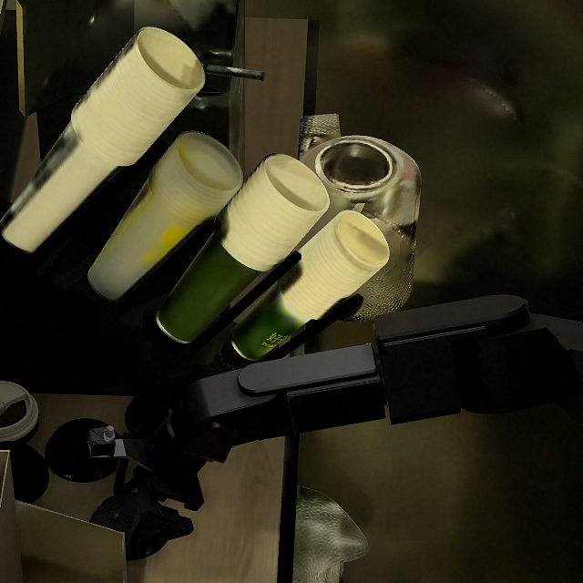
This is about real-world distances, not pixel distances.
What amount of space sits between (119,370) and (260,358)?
0.17 m

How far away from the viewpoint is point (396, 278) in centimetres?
267.9

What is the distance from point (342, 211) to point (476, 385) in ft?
0.96

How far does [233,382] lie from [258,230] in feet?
0.62

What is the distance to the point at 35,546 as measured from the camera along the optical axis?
81.99 inches

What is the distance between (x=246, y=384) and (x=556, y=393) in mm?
330

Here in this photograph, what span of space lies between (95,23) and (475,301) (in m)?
0.52

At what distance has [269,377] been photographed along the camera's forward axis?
231.6 centimetres

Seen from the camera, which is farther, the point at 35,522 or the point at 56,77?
the point at 56,77

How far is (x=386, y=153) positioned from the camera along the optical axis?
265.3 centimetres

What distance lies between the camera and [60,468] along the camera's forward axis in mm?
2510

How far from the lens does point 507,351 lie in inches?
90.12

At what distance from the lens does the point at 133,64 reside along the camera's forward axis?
2300 mm

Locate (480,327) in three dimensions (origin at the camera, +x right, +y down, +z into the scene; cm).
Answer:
(19.9, 3.8, 228.8)

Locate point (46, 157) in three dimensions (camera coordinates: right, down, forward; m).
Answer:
(-0.273, -0.150, 2.420)

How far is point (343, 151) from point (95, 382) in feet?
1.36

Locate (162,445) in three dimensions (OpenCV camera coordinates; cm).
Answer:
(-13.9, 16.7, 234.2)

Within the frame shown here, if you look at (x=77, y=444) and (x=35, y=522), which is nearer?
(x=35, y=522)

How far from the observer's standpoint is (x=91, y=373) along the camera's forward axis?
2584mm

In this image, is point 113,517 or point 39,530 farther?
point 113,517

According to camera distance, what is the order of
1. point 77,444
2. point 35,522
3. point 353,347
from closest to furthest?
point 35,522 < point 353,347 < point 77,444

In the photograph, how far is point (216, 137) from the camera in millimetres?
2476

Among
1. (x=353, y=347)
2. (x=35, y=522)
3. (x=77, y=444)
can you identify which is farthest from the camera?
(x=77, y=444)
